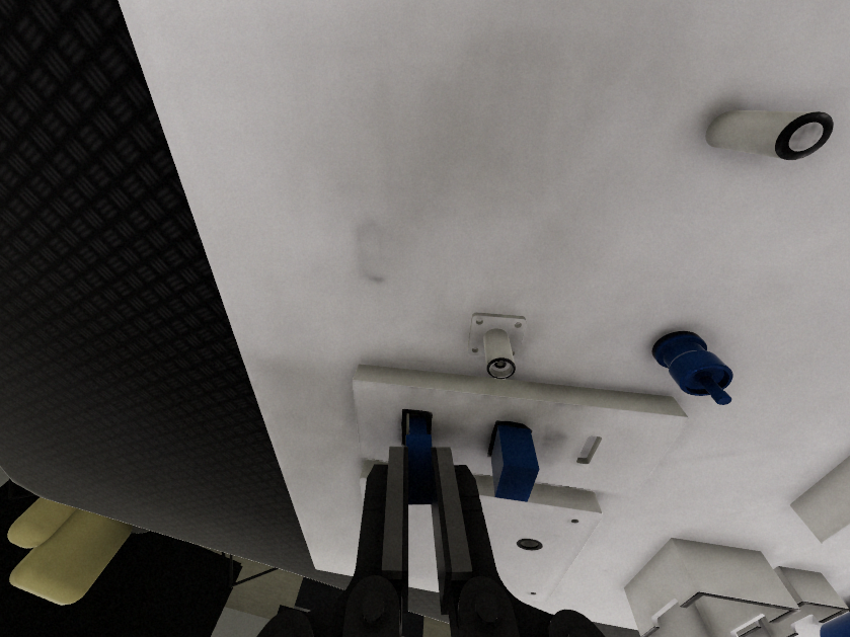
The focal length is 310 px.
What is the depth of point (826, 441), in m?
0.11
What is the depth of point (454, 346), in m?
0.11
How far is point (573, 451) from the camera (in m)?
0.12
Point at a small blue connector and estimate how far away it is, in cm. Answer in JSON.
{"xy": [682, 361], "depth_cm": 9.1}
